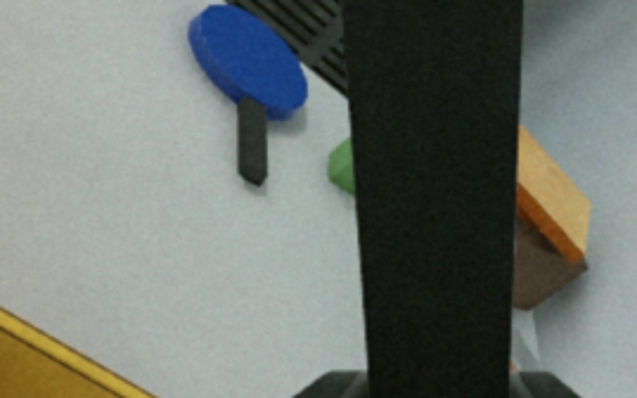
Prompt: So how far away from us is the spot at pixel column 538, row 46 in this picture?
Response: 116.2 cm

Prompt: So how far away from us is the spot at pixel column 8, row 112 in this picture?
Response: 53.3 cm

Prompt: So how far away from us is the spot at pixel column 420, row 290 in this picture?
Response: 8.5 cm

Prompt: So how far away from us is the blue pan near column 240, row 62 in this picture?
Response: 70.9 cm

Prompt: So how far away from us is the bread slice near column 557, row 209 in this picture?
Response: 73.6 cm

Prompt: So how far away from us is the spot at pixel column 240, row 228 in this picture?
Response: 60.9 cm

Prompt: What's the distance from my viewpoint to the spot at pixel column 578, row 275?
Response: 78.8 cm

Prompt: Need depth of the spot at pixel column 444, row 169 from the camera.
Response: 7.7 cm

